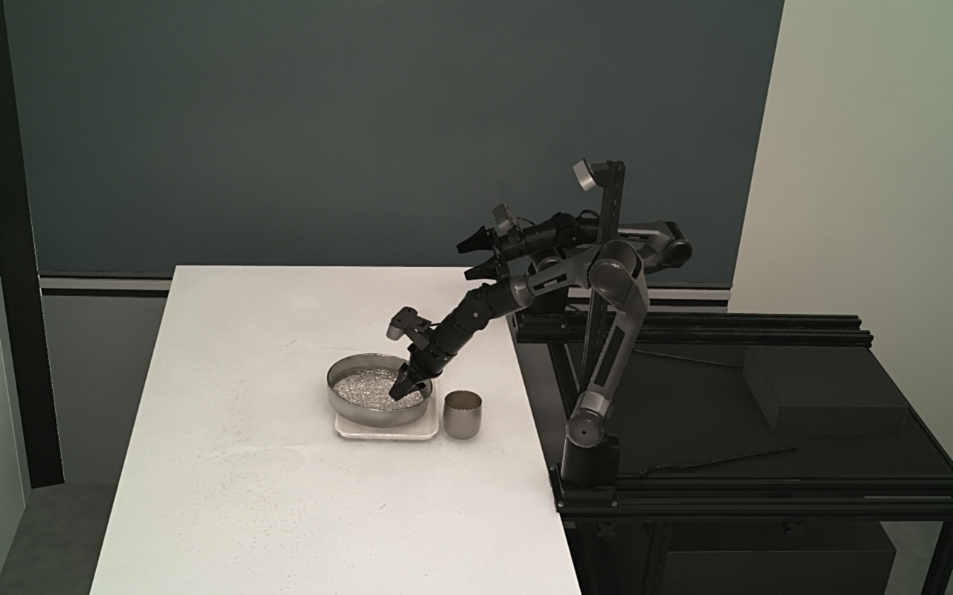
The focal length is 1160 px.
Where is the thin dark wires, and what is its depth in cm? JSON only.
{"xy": [759, 454], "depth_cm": 221.4}
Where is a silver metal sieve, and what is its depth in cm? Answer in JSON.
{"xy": [342, 404], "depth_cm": 217.2}
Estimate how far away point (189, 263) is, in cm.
290.6
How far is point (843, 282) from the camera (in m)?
3.090
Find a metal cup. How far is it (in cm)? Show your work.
Location: (467, 410)
Edges: (461, 390), (461, 440)
Size in pixels = 440 - 390 = 50 px
Physical size ~ 9.5 cm
Depth = focal length * physical size / size in pixels = 1160 * 9.5 / 50 = 220.4 cm
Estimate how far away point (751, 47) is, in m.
2.759
